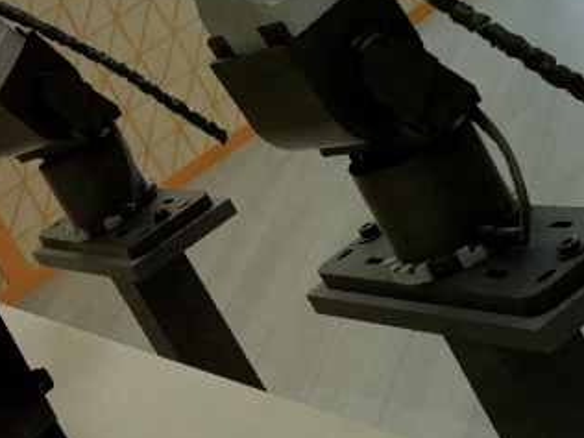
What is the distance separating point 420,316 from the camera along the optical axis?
32.75 inches

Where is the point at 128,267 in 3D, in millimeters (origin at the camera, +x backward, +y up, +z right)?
(-1161, -32, -107)

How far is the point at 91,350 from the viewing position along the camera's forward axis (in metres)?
1.094

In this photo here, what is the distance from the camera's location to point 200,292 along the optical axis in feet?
4.166

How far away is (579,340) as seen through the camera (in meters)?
0.857

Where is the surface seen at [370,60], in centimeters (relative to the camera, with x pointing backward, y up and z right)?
(-76.9, 6.9, 3.4)

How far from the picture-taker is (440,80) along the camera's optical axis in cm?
79.7

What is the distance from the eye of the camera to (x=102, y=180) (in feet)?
4.018

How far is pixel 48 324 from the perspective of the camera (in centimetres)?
119.7

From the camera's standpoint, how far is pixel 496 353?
0.838 m

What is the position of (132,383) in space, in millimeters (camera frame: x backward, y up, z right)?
(-998, -93, -90)

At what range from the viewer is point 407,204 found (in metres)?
0.816
